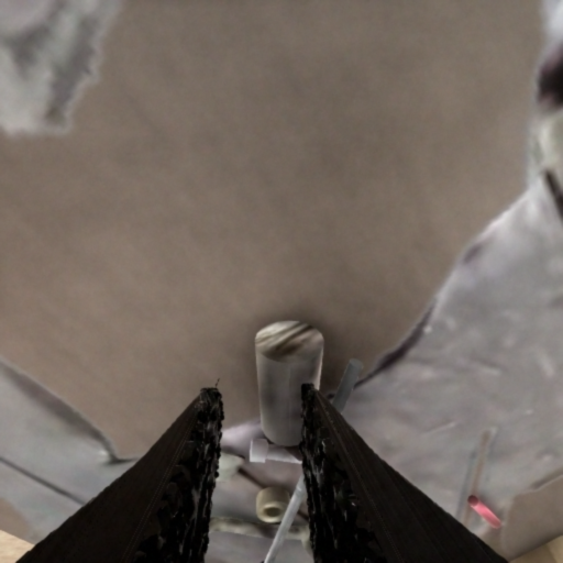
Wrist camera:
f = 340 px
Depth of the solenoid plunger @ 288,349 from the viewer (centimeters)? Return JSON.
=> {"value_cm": 9.4}
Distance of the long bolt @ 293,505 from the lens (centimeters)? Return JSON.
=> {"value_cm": 12.6}
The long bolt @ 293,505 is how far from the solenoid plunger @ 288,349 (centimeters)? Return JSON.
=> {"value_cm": 7.1}
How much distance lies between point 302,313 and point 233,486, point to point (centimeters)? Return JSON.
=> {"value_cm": 8.6}
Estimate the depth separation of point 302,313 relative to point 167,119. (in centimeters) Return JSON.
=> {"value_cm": 2.5}
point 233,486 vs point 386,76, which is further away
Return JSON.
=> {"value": "point 233,486"}
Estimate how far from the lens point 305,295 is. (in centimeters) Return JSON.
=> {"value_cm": 10.3}
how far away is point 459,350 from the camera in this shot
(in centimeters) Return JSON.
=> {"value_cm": 11.5}
